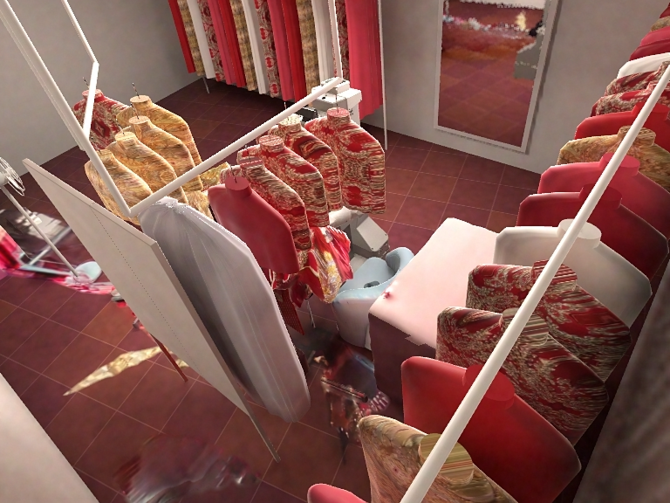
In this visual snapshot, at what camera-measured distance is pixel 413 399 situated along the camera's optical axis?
3.820 ft

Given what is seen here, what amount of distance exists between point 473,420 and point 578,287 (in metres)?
0.456

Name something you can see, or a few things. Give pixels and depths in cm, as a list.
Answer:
- plain red garment (231, 200): 162.4 cm
- multicolour embroidered garment (319, 292): 248.3 cm

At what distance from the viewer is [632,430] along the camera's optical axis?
1.775 m

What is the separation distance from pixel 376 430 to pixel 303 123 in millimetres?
1998

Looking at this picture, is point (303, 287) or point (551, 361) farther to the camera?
point (303, 287)

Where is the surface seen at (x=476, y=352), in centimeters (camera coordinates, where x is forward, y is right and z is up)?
(116.7, 37.3, -26.5)

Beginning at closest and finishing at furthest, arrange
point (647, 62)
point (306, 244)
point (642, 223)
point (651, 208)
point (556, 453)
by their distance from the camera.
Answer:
point (556, 453) → point (642, 223) → point (651, 208) → point (306, 244) → point (647, 62)

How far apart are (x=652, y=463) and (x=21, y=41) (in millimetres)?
2011

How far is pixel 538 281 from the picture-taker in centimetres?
102.4

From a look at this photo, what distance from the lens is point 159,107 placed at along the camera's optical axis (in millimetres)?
2222

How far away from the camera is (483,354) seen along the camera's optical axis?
1151 mm

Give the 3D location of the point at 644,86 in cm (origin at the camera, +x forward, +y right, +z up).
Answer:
(188.9, 131.6, 70.4)

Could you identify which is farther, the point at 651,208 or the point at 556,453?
the point at 651,208

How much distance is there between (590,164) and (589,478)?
66.07 inches

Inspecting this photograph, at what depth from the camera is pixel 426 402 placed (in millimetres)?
1110

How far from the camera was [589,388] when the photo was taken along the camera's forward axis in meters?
1.027

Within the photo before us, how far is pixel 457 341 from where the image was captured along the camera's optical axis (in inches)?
47.52
